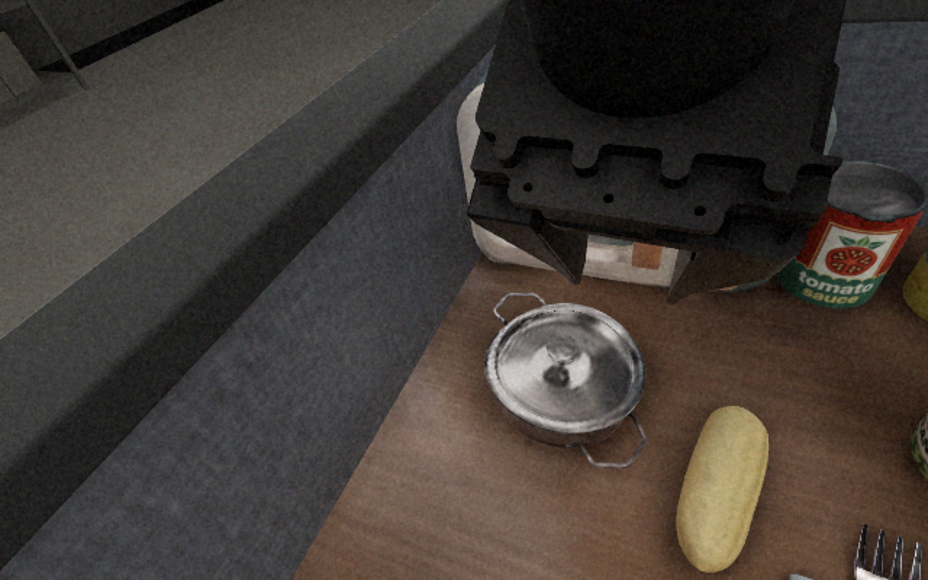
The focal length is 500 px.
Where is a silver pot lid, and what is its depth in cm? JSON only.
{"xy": [573, 355], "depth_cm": 28.5}
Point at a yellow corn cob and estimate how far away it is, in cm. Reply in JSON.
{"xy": [715, 493], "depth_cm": 23.9}
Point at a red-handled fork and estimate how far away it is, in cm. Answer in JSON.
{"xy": [862, 547], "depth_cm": 23.5}
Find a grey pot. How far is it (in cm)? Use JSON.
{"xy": [538, 432], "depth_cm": 28.5}
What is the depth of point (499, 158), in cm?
12.3
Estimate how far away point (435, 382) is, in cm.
34.2
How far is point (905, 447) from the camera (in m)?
0.27
